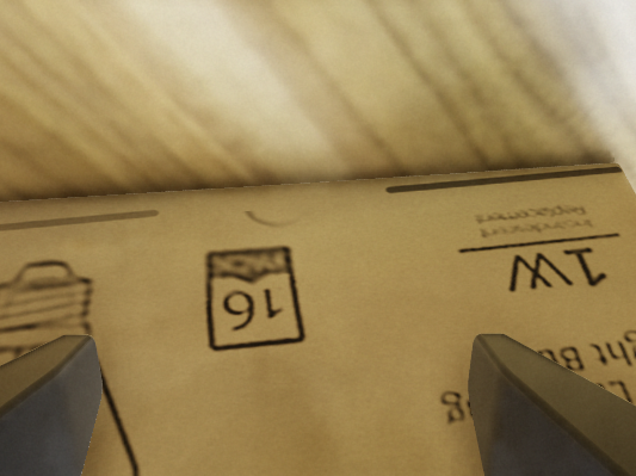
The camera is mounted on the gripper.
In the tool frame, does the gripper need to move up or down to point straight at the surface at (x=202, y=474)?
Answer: In the gripper frame, pointing straight at the surface at (x=202, y=474) requires the gripper to move down.
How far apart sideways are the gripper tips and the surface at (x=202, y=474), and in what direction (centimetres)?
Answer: 1.4 centimetres to the left to line up with the surface at (x=202, y=474).
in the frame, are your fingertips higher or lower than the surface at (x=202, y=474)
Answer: The fingertips are higher in the frame.
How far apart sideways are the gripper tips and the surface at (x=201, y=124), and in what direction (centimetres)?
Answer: 1.8 centimetres to the left to line up with the surface at (x=201, y=124).
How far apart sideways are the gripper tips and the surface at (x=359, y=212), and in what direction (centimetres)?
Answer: 1.4 centimetres to the right to line up with the surface at (x=359, y=212).
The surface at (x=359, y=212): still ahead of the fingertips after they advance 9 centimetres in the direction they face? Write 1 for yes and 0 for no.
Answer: 0
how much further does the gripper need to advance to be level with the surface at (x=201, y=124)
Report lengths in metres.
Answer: That'd be 0.060 metres.
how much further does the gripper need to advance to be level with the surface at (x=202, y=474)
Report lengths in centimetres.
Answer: Still 0.5 centimetres.
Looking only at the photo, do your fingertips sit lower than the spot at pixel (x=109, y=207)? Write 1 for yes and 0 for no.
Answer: 1.
